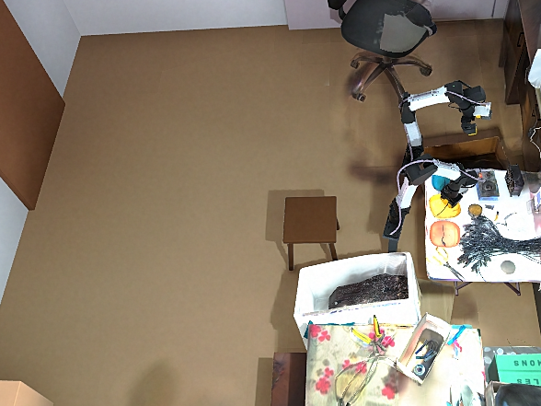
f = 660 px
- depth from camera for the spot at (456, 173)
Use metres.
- around 2.93 metres
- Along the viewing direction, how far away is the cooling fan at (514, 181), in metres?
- around 3.11 metres
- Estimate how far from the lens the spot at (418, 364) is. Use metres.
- around 2.77 metres
